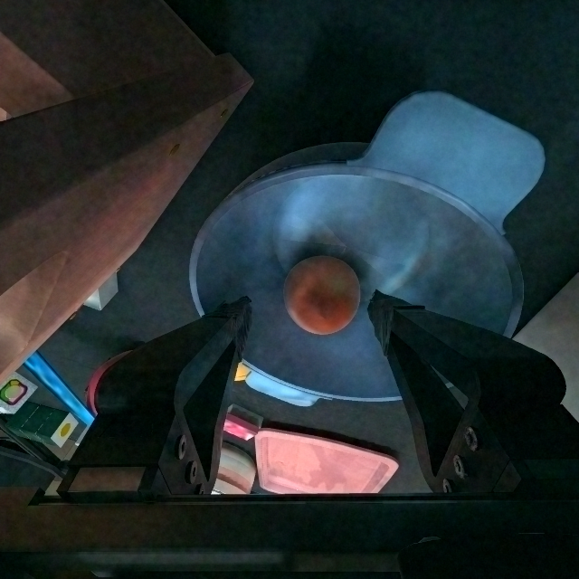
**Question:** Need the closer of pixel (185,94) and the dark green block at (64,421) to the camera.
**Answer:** pixel (185,94)

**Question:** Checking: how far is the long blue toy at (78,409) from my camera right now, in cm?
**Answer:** 23.4

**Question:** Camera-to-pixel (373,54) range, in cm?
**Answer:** 10.7

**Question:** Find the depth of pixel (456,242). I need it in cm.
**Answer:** 13.0

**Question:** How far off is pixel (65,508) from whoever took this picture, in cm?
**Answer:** 6.0

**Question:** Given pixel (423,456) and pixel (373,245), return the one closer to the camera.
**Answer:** pixel (423,456)

